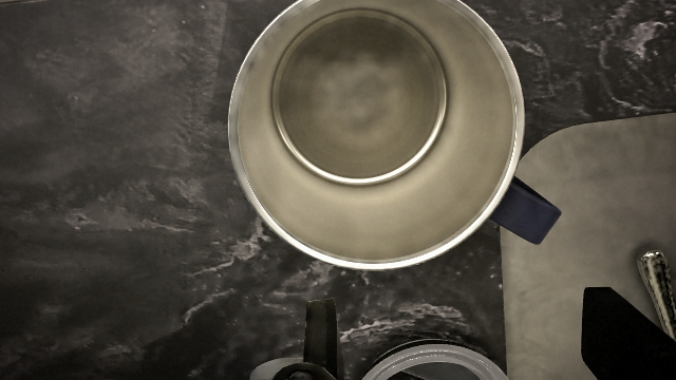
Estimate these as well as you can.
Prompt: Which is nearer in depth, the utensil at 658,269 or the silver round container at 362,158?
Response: the silver round container

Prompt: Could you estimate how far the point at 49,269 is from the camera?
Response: ~295 mm

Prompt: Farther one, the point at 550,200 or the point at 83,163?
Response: the point at 550,200

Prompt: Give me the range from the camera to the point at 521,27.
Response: ~271 mm

